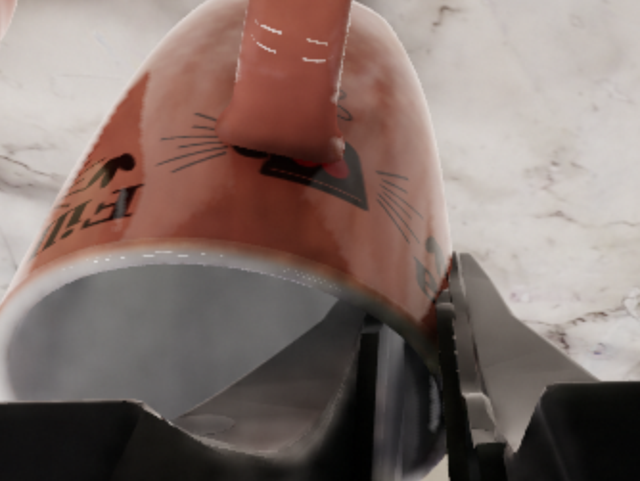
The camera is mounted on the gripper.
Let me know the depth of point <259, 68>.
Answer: 4 in
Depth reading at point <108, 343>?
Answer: 6 in
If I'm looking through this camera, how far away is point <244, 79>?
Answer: 4 in
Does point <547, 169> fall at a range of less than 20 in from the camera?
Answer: yes
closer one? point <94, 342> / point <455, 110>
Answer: point <94, 342>
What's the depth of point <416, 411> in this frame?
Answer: 5 in
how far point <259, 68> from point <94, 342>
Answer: 3 in
